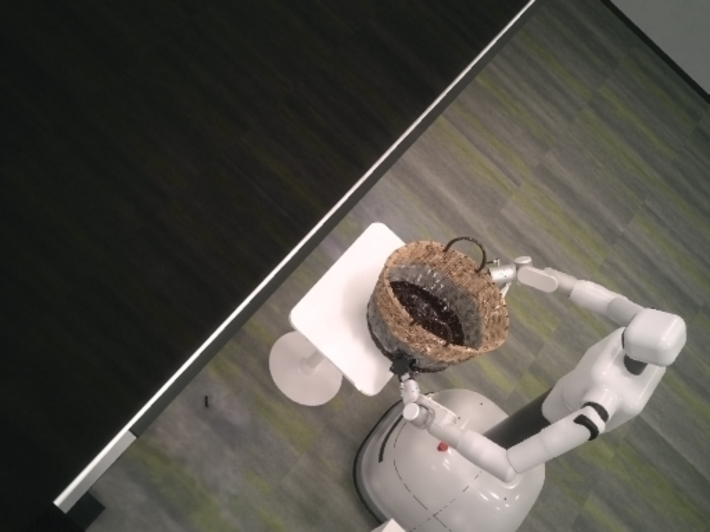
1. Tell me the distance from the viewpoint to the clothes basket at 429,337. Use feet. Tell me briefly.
13.6 ft, roughly.
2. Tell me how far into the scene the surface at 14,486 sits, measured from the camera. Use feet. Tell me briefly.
Looks like 14.0 ft.
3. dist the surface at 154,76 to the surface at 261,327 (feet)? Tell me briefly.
Somewhere around 3.7 ft.
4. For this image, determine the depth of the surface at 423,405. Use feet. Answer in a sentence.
That's 13.4 ft.
